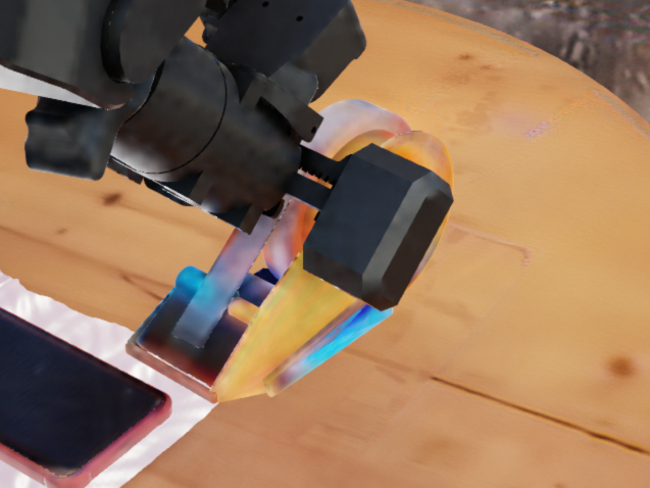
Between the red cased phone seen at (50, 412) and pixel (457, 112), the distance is 354mm.
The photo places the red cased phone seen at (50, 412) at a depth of 879mm.
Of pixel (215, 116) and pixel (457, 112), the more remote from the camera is pixel (457, 112).
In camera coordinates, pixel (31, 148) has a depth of 696mm.
